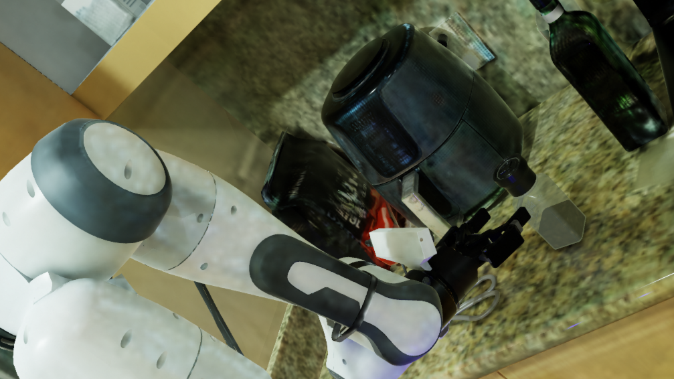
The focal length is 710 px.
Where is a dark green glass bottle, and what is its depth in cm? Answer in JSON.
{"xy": [569, 48], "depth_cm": 103.7}
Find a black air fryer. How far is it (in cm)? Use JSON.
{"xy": [388, 99], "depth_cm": 121.6}
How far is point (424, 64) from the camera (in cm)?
124.2
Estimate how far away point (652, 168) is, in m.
1.092
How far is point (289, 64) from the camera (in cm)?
147.6
